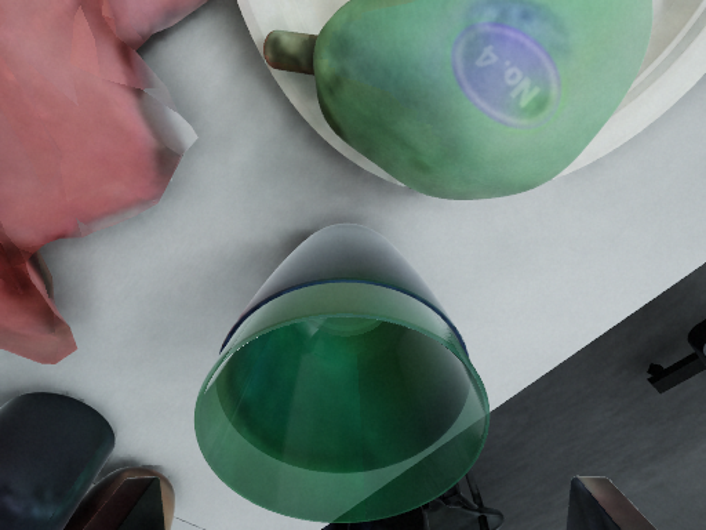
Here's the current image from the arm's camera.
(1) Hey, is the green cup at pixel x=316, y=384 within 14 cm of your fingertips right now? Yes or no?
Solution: yes
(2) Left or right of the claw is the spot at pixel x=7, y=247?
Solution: left
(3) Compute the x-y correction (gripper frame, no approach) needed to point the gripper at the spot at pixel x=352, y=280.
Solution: 0.3 cm to the left and 4.7 cm up
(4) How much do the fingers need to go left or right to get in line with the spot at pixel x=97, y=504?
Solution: 15.6 cm to the left
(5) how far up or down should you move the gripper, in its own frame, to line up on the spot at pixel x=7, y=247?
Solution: 5.2 cm up
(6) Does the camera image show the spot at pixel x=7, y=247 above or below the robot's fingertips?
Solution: above
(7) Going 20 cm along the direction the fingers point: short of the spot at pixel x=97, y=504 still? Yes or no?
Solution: no
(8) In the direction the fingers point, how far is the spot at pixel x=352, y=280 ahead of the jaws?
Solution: 1.1 cm
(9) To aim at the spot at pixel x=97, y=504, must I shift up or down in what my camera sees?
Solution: down
